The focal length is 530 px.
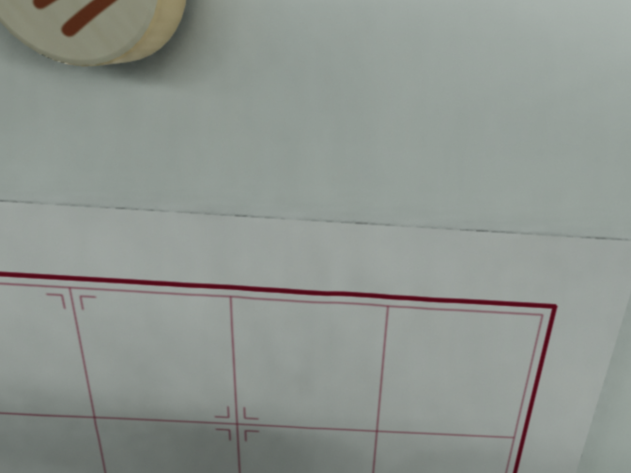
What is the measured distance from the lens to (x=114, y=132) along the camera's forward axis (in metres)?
0.096

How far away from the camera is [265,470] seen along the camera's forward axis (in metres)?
0.116

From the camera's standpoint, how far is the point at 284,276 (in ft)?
0.325

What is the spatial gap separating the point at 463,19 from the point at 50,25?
0.059m

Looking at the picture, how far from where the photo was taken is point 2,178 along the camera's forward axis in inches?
3.96

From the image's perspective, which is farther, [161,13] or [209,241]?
[209,241]

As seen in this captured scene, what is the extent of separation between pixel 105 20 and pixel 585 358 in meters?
0.100

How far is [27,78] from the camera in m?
0.094

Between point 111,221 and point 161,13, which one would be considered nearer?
point 161,13

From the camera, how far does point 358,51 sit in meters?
0.087

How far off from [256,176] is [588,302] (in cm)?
6.6

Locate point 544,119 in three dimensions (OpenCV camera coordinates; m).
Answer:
(0.039, -0.020, 0.087)

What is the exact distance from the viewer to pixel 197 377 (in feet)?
0.358

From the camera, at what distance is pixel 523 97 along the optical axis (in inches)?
3.39

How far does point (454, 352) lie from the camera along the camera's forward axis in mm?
101

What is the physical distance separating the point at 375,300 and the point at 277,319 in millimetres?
19

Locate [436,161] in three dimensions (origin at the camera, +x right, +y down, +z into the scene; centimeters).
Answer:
(2.1, -1.3, 9.1)

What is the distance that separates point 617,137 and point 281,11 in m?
0.059

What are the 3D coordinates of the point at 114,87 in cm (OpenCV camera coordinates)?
(-3.2, -2.4, 9.3)

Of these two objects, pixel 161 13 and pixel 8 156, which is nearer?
pixel 161 13

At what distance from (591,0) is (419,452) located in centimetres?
9.2
